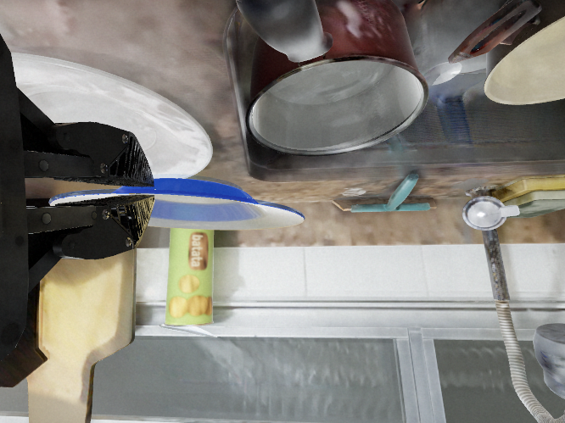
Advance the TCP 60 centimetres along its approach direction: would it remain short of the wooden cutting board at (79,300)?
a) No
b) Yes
a
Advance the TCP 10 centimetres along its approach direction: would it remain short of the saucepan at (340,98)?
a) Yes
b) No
a
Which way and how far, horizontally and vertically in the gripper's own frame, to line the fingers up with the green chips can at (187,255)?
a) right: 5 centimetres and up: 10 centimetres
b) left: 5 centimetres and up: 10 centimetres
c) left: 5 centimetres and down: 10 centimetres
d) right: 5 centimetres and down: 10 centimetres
c
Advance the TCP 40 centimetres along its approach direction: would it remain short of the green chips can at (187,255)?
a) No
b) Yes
a
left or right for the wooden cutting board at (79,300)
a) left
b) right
a
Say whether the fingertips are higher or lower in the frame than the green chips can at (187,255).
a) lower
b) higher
b
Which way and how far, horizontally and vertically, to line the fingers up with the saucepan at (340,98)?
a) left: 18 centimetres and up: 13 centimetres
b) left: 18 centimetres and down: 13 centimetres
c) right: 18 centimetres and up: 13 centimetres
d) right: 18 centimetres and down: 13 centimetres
c
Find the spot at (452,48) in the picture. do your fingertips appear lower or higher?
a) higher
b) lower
b
